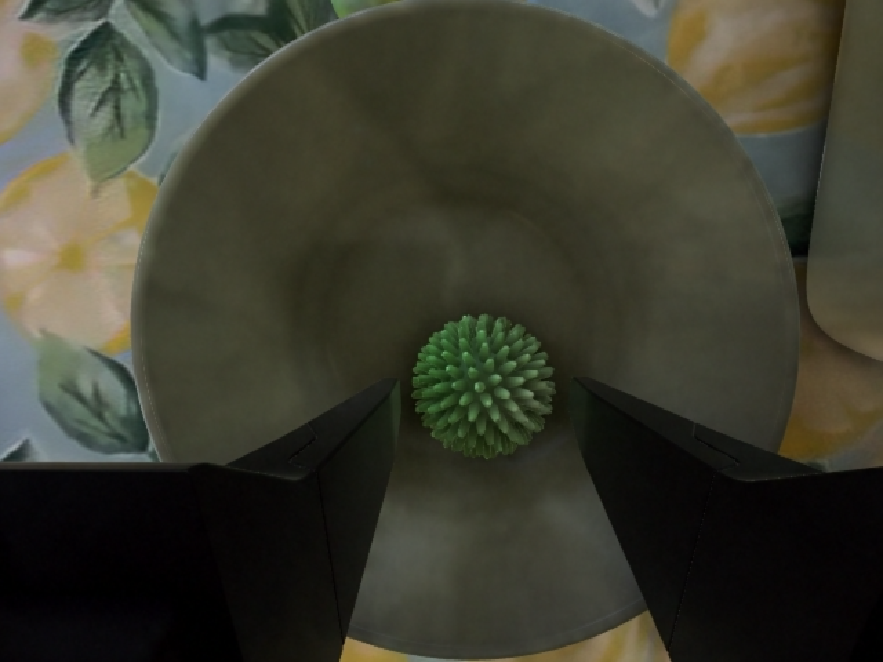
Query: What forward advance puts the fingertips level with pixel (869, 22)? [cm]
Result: Approximately 7.5cm
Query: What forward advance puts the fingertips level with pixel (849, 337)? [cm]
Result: Approximately 4.2cm
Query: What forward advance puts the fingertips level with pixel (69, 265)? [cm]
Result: Approximately 4.8cm
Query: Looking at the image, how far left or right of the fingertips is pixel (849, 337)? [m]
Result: 0.135m to the right
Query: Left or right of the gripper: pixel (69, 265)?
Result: Left
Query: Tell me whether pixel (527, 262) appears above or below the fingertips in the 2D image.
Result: Above
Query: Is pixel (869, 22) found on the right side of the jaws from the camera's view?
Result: Yes
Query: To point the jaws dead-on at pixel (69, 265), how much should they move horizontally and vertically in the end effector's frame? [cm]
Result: 15.5cm to the left, 2.7cm up
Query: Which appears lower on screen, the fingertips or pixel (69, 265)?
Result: The fingertips
